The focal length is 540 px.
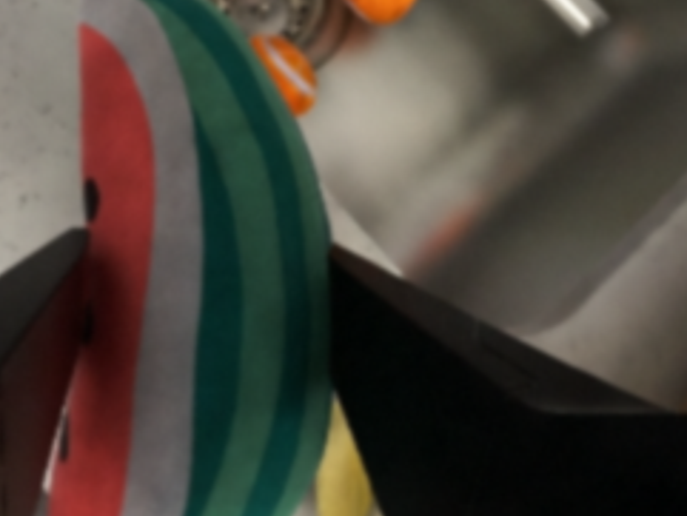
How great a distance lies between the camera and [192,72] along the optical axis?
0.09 m

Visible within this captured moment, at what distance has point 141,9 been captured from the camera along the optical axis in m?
0.09

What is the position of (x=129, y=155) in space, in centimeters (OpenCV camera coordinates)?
(-3.7, -1.7, 8.6)

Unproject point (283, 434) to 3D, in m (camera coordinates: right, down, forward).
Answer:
(-0.013, 0.027, 0.096)

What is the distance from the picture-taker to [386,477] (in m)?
0.09

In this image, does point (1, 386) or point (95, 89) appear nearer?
point (1, 386)

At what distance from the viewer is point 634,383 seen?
0.887 feet

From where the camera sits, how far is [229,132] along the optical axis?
3.42 inches

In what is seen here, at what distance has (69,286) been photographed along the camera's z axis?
7.6 cm

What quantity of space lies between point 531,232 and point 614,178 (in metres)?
0.05

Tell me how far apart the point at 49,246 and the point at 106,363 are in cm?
2.1

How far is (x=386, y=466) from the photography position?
9.1cm

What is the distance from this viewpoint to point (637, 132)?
0.36 metres

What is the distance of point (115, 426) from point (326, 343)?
0.04 m
